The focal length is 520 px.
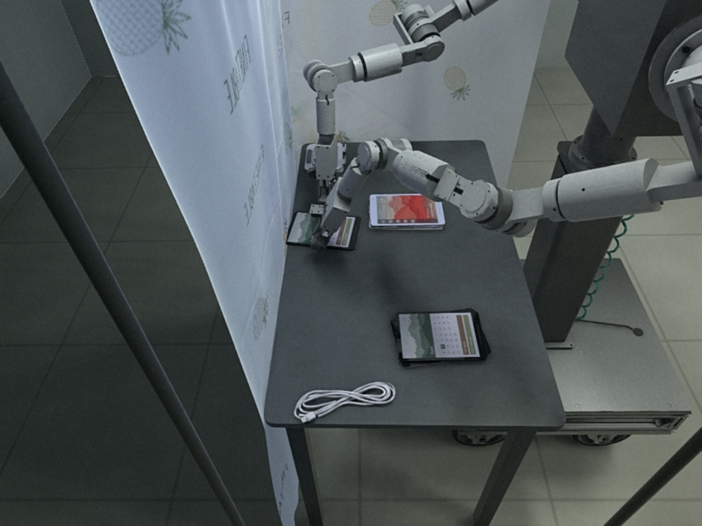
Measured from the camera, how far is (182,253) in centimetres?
244.2

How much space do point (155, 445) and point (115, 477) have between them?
0.152m

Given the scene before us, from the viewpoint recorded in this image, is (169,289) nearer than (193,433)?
No

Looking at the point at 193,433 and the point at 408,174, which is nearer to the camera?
the point at 193,433

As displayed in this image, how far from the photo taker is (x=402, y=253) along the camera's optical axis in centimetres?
135.7

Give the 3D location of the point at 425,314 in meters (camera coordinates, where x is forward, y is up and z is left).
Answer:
(1.200, -0.119, -0.171)

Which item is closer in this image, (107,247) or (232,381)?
(232,381)

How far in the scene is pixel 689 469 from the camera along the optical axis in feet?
5.544

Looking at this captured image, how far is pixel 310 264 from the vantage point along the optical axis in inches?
52.75

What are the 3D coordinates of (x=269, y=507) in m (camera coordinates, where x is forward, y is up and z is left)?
(1.642, -0.771, 0.258)

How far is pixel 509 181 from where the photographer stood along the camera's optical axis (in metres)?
2.751

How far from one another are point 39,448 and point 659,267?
2.565 metres

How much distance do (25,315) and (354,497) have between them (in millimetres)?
1586

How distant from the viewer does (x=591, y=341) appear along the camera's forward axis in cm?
154.2

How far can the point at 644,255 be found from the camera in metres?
2.354

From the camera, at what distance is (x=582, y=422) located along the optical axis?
1475mm

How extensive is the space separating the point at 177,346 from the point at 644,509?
1717 millimetres
